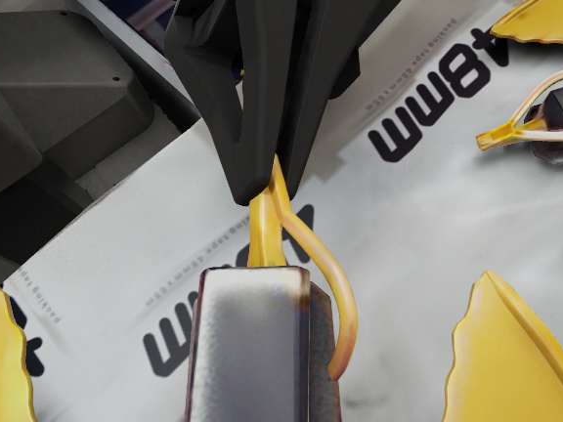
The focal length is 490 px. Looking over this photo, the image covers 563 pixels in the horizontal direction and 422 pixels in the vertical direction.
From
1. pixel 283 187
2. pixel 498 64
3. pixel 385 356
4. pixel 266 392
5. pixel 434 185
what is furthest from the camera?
pixel 498 64

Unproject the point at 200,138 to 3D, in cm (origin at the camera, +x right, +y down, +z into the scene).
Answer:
(-4.4, -3.9, 26.4)

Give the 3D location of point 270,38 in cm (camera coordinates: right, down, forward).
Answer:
(-0.3, -4.1, 11.8)

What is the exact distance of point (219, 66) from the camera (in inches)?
6.21

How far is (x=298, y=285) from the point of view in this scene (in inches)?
3.83

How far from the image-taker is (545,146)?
23.0 centimetres

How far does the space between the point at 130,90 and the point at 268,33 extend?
0.71 m

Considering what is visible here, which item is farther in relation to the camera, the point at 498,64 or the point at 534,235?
the point at 498,64

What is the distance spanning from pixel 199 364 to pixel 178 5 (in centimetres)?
11.3

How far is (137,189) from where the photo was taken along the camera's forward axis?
0.26 metres

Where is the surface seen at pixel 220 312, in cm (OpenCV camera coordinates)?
(-1.2, 2.0, 9.7)

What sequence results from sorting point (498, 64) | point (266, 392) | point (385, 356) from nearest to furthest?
1. point (266, 392)
2. point (385, 356)
3. point (498, 64)

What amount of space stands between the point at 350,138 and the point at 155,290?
0.409 feet

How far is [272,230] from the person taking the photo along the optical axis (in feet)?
0.38

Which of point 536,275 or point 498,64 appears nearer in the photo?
point 536,275

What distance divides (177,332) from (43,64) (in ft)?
2.10

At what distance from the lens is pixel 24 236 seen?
62.6 centimetres

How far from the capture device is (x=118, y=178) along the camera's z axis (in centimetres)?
83.0

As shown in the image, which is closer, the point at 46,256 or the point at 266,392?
the point at 266,392

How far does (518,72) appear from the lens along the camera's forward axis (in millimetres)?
261

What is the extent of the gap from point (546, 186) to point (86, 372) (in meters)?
0.23

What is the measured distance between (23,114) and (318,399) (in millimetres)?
726

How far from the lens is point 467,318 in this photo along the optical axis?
4.28 inches
